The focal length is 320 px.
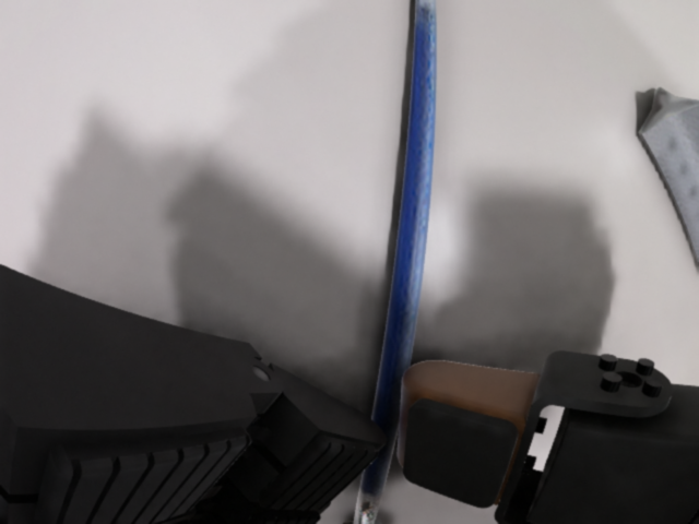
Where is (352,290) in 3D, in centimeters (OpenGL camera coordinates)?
(0.1, -0.6, -6.8)

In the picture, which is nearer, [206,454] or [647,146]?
[206,454]

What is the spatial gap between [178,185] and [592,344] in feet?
0.40

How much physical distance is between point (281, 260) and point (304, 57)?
0.04 metres

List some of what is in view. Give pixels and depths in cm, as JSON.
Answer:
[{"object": "blue paintbrush", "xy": [401, 323], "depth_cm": 6.3}]

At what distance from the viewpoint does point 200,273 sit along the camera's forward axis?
0.07m

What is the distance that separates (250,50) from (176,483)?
3.00 inches

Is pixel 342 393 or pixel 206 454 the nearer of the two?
pixel 206 454

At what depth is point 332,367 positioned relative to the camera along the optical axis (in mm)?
73

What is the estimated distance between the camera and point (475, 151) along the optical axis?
0.204ft

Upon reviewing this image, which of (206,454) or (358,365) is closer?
(206,454)

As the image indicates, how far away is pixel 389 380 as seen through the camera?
0.216 feet

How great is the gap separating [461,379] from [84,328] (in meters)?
0.06

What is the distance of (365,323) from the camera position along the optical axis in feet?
0.23

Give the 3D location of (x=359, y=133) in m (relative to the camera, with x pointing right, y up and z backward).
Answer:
(0.002, 0.026, -0.061)

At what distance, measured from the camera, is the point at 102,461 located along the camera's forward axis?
0.63 inches

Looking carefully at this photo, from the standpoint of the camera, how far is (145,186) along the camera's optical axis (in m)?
0.06

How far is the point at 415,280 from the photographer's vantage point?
0.06 m
